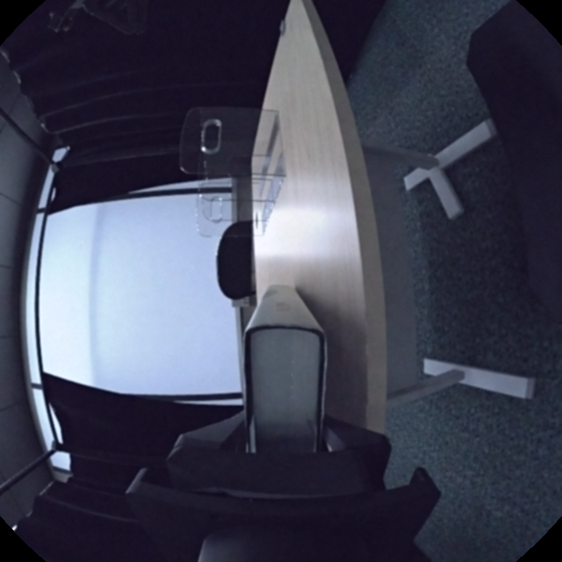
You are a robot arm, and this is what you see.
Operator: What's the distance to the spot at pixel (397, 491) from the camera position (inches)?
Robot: 2
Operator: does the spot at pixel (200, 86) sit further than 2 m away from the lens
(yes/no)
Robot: No.
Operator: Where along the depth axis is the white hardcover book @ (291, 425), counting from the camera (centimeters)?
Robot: 11
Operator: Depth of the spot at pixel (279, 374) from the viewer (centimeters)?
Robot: 11
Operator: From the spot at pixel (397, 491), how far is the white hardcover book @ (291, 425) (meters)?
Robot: 0.07
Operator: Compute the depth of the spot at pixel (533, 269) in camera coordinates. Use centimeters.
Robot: 27
